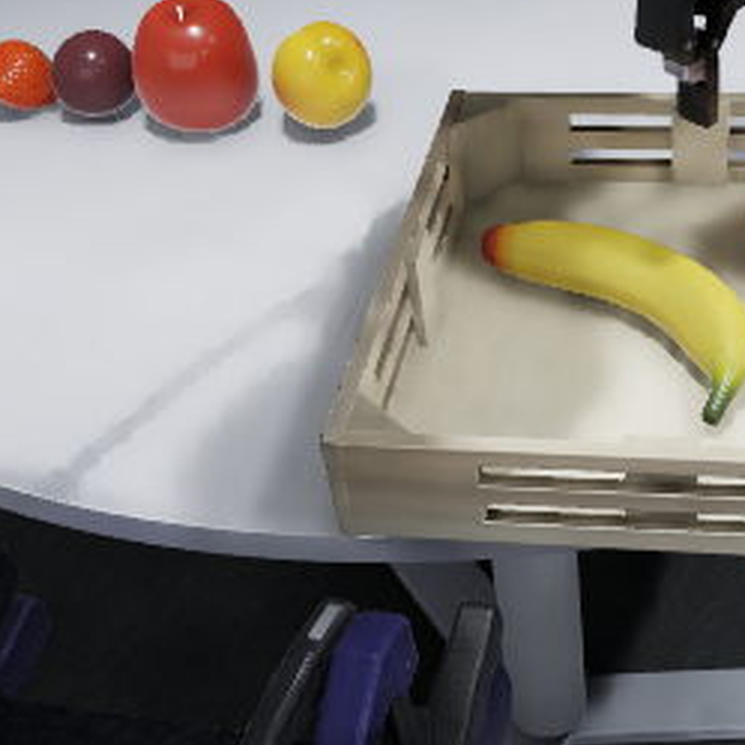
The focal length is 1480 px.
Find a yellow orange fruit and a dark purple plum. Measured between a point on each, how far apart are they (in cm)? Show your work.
Yellow orange fruit: pixel (309, 85), depth ≈ 86.0 cm
Dark purple plum: pixel (94, 58), depth ≈ 89.6 cm
Difference across the image ≈ 13.9 cm
Depth difference = 89.6 − 86.0 = 3.6 cm
Distance = √(difference across the image² + depth difference²) = √(13.9² + 3.6²) = 14.4 cm
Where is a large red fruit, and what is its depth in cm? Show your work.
Position in the image: (198, 76)
Edges: (131, 62), (256, 62)
Size in pixels = 256 − 131 = 125 px
True size ≈ 7.3 cm
Distance from the camera = focal length × true size ÷ size in pixels = 1480 × 7.3 ÷ 125 = 86.4 cm
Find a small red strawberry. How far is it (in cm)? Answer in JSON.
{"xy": [19, 82], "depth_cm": 91.7}
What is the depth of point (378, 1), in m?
1.026
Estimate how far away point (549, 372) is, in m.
0.711
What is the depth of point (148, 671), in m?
1.602
